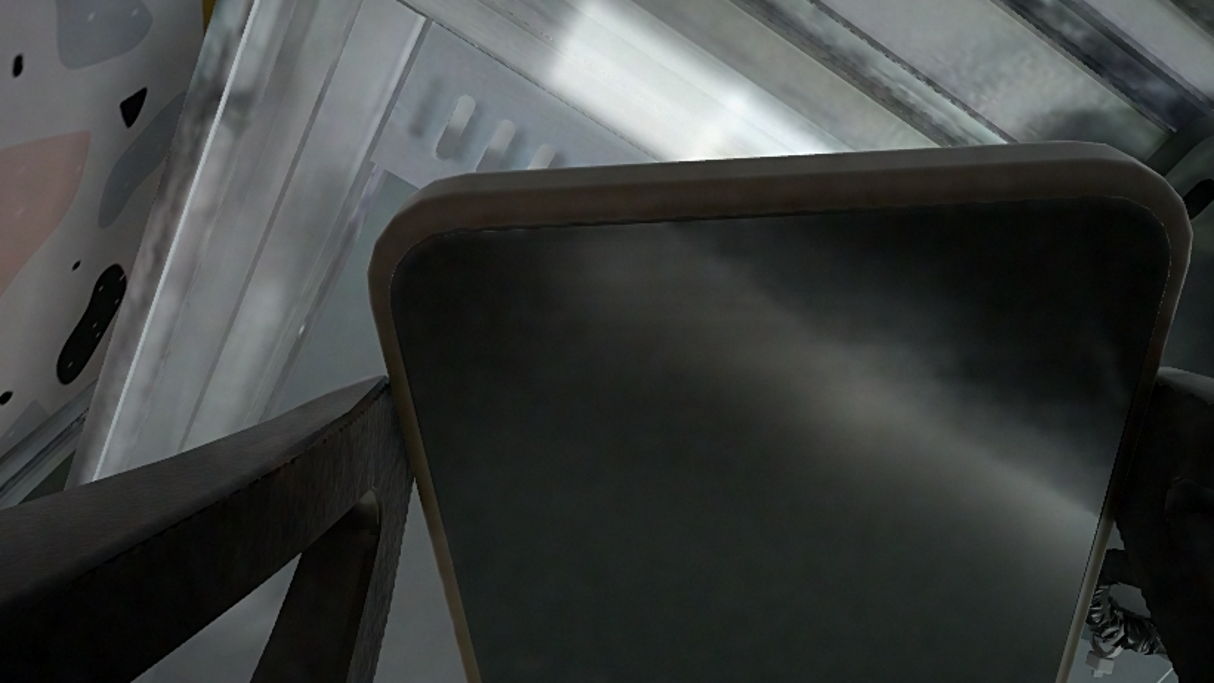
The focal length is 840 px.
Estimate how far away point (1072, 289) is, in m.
0.077
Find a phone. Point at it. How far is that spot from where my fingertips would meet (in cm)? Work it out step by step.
Where the fingertips would meet: at (761, 406), depth ≈ 9.5 cm
Phone: at (825, 617), depth ≈ 10.0 cm
Forward = object depth - fingertip depth = 10.0 - 9.5 = 0.5 cm
Right of the fingertips ≈ 0.8 cm
Down from the fingertips ≈ 2.5 cm
Distance = √(forward² + right² + down²) = √(0.5² + 0.8² + 2.5²) = 2.7 cm
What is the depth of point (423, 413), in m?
0.085
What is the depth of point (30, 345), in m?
0.252
